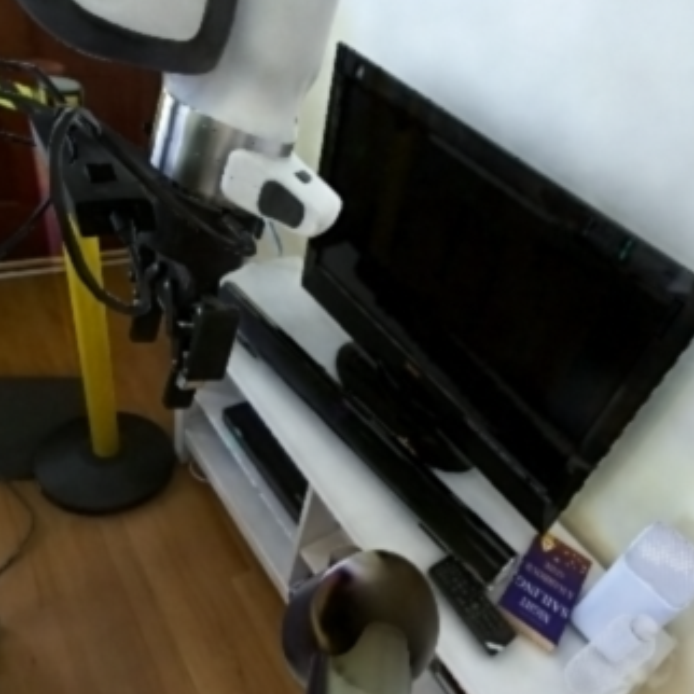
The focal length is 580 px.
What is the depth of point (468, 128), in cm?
86.7
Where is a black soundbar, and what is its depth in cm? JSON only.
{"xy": [453, 526], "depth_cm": 95.4}
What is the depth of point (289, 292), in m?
1.407
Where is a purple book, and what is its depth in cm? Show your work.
Pixel: (542, 600)
Endpoints: (515, 574), (573, 605)
Size in the image = sqrt((573 - 515)^2 + (605 - 574)^2) = 66 px
Real size: about 10.4 cm
Distance = focal length * real size / size in the image = 580 * 10.4 / 66 = 91.4 cm
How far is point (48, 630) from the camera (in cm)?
130.5
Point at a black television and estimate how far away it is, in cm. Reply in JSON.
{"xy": [529, 354], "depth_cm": 92.4}
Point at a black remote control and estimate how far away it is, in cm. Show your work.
Pixel: (460, 591)
Endpoints: (437, 562), (504, 646)
Size in the image = sqrt((504 - 437)^2 + (646 - 562)^2) = 107 px
Real size: about 15.7 cm
Distance = focal length * real size / size in the image = 580 * 15.7 / 107 = 85.1 cm
